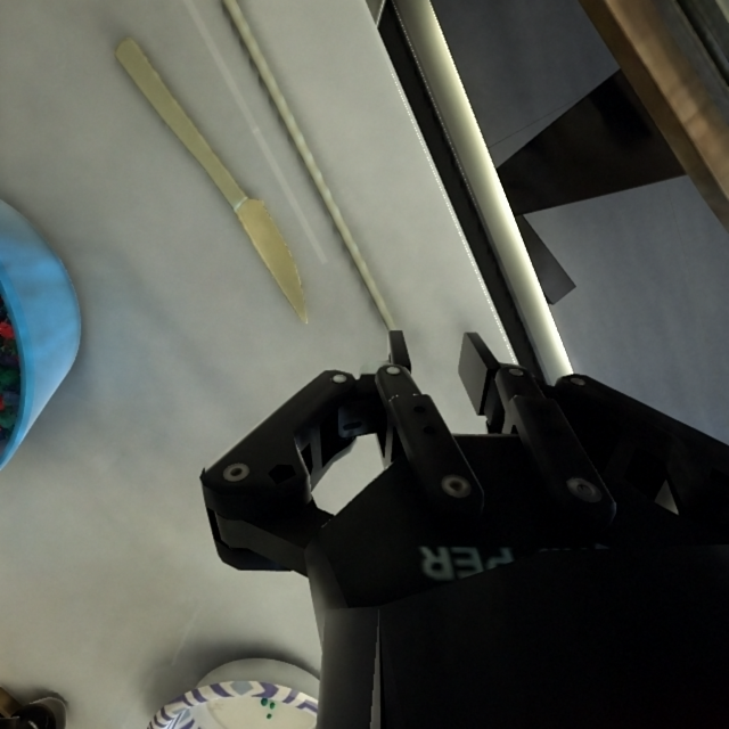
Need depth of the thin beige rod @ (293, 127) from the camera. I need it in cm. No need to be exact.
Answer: about 17cm
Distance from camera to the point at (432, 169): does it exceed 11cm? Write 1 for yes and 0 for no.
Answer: 1
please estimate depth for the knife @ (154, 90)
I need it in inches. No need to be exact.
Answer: about 7in
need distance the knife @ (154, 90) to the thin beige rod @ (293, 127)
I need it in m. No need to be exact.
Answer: about 0.07m
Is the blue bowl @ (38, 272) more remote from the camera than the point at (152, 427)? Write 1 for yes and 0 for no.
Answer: 0
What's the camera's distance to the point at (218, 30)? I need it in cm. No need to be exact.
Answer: about 16cm
